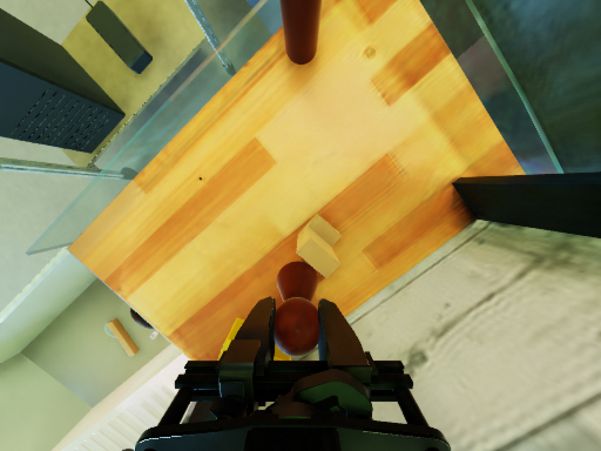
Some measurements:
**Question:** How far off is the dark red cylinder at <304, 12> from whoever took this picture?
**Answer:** 4.3 inches.

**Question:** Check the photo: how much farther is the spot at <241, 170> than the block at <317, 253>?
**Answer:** 1.8 inches.

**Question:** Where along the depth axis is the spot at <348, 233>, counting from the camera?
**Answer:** 7.1 inches.

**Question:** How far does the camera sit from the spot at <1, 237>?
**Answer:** 29.4 inches.

